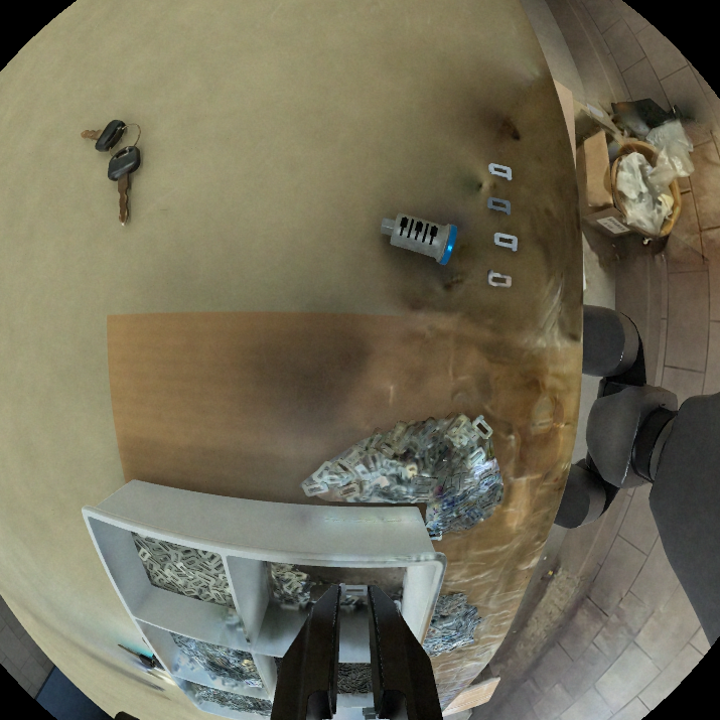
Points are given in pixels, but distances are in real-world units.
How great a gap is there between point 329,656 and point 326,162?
0.178 m

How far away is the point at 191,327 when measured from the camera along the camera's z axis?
127 millimetres

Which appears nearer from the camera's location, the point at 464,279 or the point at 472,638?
the point at 464,279

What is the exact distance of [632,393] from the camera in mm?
282

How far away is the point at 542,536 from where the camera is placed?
5.68 inches

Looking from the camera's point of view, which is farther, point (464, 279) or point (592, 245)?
point (592, 245)

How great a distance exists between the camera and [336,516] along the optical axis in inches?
5.04

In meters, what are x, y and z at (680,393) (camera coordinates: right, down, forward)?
(1.309, 0.122, 0.806)

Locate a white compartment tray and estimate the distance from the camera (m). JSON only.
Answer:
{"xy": [336, 544], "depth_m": 0.107}

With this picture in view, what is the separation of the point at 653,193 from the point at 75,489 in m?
1.628

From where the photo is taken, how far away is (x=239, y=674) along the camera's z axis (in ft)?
0.390

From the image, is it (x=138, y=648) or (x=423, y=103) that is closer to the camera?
(x=423, y=103)

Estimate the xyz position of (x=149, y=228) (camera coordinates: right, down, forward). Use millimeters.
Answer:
(-101, -65, 120)

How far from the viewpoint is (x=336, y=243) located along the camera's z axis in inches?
4.88

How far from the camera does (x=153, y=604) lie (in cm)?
11.6

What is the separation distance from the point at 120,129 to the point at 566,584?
2007mm

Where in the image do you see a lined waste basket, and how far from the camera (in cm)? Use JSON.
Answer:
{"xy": [629, 181], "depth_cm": 74.8}

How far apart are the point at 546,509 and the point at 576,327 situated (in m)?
0.100

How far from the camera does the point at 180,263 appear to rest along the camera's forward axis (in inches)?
4.84
